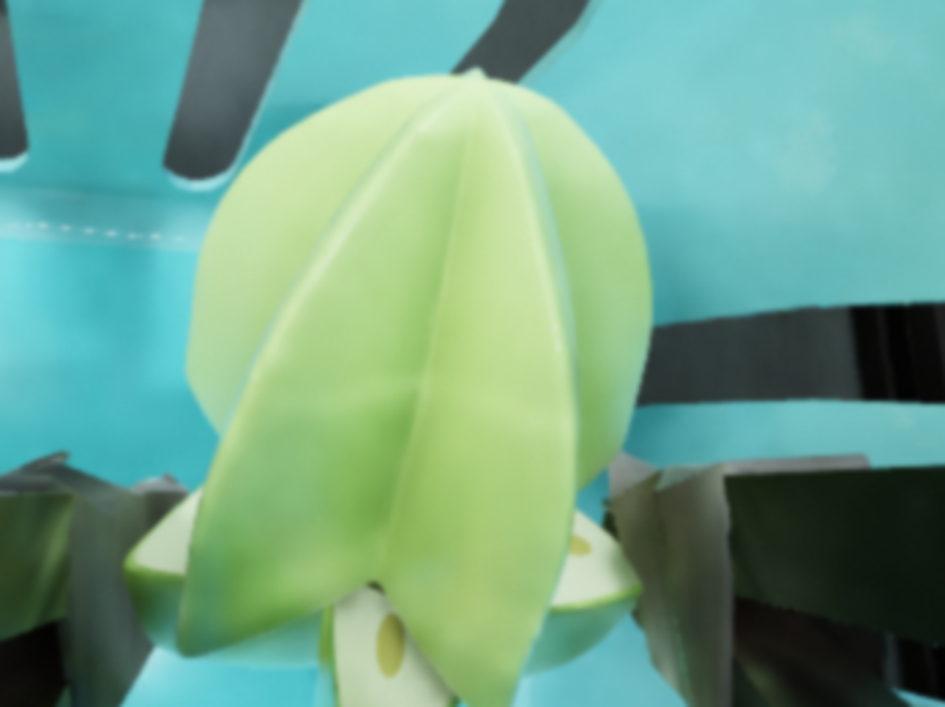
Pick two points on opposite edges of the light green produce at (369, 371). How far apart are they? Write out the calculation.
Real size ≈ 4.5 cm
Edges: (189, 330), (627, 431)
Size in pixels = √((627 - 189)² + (431 - 330)²) = 449 px
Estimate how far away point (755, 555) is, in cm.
6.5
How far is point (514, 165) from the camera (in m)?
0.054
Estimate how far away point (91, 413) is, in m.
0.131
